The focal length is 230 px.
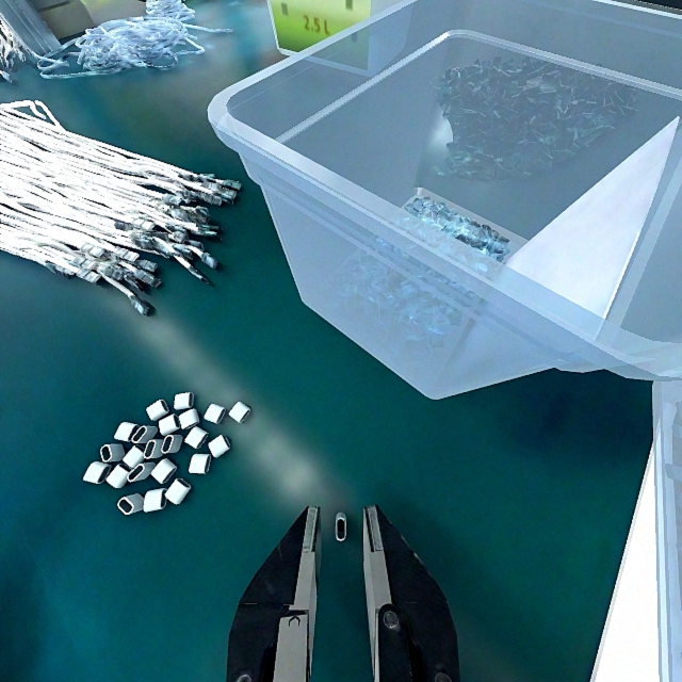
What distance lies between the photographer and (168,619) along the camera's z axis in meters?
0.122

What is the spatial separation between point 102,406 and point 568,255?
0.295m

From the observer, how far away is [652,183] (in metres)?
0.087

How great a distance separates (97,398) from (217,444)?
101 mm

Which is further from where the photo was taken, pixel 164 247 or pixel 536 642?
pixel 164 247

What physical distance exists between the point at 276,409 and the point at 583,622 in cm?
20.2

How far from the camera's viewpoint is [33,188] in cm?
23.0

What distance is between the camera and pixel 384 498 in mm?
142

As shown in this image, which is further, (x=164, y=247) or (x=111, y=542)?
(x=164, y=247)

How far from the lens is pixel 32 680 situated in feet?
0.373

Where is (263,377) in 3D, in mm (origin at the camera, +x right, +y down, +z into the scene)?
(-57, 27, 171)

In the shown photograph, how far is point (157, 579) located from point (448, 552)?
0.163 meters

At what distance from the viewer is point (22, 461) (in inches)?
5.93

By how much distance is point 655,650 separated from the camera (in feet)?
0.376

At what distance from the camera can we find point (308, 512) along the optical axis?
105mm

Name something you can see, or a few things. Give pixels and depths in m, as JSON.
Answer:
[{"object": "white board", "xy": [630, 602], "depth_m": 0.121}, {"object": "white paper", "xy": [589, 248], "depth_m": 0.098}]

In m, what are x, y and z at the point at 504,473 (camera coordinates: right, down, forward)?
(0.103, 0.084, 0.146)
